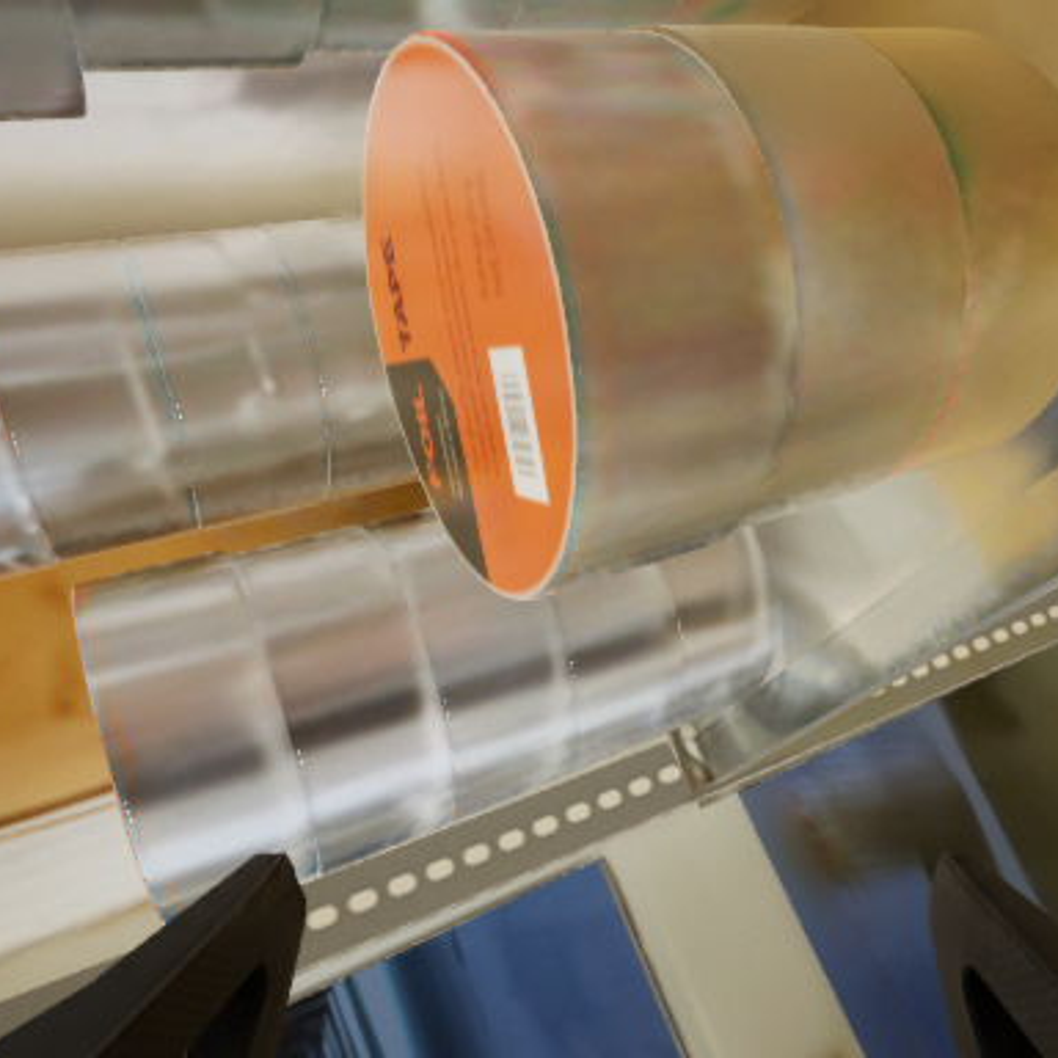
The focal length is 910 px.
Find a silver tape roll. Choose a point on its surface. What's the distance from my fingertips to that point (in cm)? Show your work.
Where the fingertips would meet: at (615, 886), depth: about 13.3 cm
Silver tape roll: at (582, 447), depth: about 16.8 cm
Ahead = object depth - fingertip depth = 16.8 - 13.3 = 3.5 cm
Right of the fingertips: about -0.7 cm
Down from the fingertips: about -6.8 cm
Total distance = sqrt(ahead^2 + right^2 + down^2) = sqrt(3.5^2 + (-0.7)^2 + (-6.8)^2) = 7.7 cm
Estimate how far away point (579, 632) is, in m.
0.349
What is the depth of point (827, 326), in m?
0.189
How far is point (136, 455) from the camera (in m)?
0.331
